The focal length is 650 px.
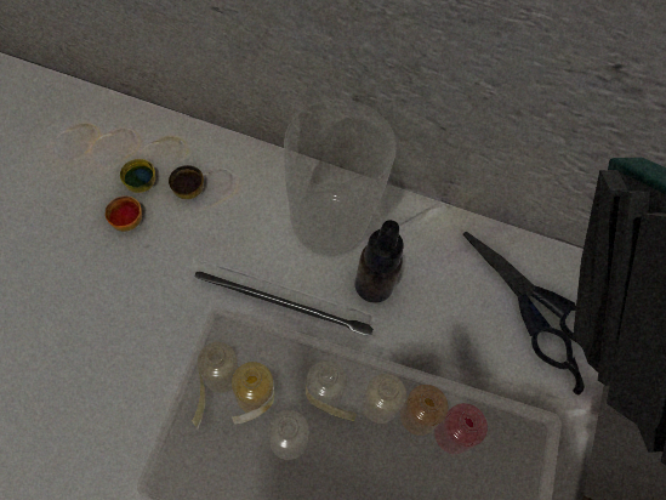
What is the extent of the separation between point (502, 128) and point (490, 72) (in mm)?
50

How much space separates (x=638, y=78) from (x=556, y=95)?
44 mm

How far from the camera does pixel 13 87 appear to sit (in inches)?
21.22

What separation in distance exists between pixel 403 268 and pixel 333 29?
18.7cm

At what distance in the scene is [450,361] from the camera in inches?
18.10

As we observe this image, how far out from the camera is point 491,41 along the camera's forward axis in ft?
1.137

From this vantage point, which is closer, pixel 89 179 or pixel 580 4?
pixel 580 4

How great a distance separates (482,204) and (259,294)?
180mm

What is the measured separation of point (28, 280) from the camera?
1.528 feet

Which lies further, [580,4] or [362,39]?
[362,39]

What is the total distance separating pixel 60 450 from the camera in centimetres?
41.8

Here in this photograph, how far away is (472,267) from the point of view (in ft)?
1.613

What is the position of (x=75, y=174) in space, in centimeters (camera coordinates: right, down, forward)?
(-20.4, -6.1, 50.6)

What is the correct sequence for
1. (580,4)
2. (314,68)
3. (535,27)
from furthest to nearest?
1. (314,68)
2. (535,27)
3. (580,4)

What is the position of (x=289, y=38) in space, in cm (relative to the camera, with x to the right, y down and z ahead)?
(-2.7, -13.3, 40.1)

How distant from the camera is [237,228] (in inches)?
19.44

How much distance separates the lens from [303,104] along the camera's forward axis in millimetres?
462
